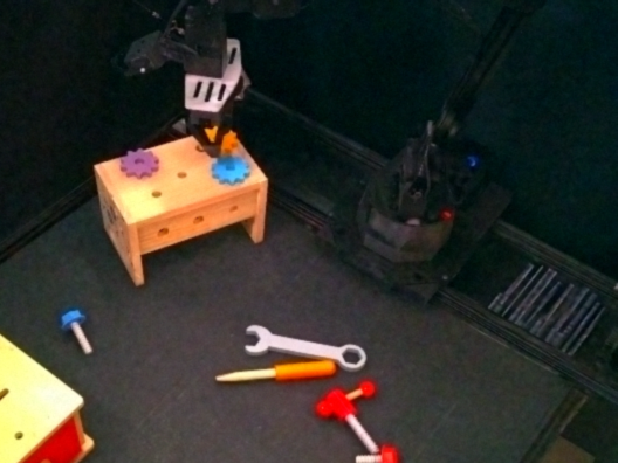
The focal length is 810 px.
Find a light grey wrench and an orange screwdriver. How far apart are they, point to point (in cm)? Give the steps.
Light grey wrench: pixel (270, 341), depth ≈ 107.8 cm
Orange screwdriver: pixel (296, 372), depth ≈ 104.0 cm
Difference in the image plane ≈ 4.8 cm
Depth difference = 107.8 - 104.0 = 3.8 cm
Straight-line distance = √(difference in the image plane² + depth difference²) = √(4.8² + 3.8²) = 6.1 cm
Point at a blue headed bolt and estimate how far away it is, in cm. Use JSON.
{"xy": [76, 318], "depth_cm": 106.8}
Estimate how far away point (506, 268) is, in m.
1.192
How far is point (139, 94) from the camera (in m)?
1.255
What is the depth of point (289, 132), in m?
1.372
